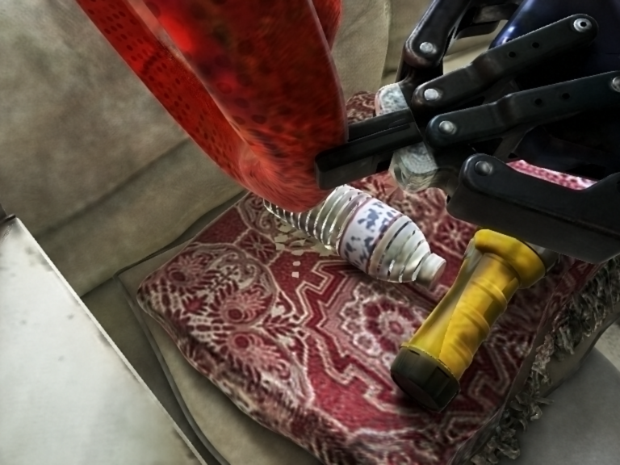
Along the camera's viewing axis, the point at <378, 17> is 74.3 cm out.
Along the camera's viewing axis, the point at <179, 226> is 65.4 cm out.
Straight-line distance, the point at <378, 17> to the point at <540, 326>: 45.8 cm.
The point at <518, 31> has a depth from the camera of 20.0 cm.
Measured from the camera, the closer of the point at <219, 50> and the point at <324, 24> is the point at <219, 50>.
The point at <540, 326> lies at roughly 52.5 cm from the camera.
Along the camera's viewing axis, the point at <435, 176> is 19.1 cm out.
